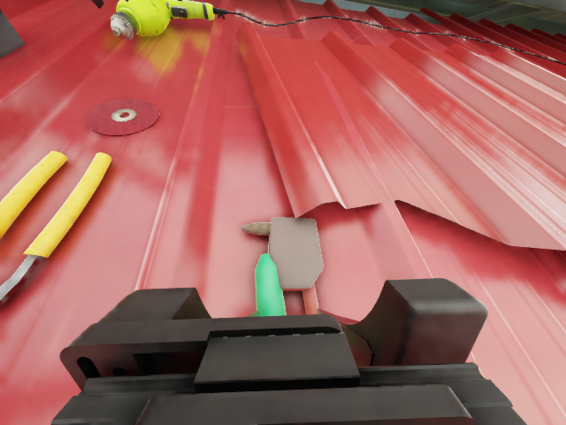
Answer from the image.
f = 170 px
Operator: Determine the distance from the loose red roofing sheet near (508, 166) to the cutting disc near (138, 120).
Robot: 668 mm.
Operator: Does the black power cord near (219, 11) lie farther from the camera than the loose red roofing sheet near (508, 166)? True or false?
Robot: True.
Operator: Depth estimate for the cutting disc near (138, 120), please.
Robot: 283 mm.
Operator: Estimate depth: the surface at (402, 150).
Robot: 293 mm.
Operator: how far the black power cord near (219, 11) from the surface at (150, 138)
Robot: 555 mm.
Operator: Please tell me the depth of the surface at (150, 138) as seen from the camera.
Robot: 270 mm.
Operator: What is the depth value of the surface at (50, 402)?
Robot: 125 mm.
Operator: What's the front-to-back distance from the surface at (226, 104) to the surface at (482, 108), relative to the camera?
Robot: 62 mm.
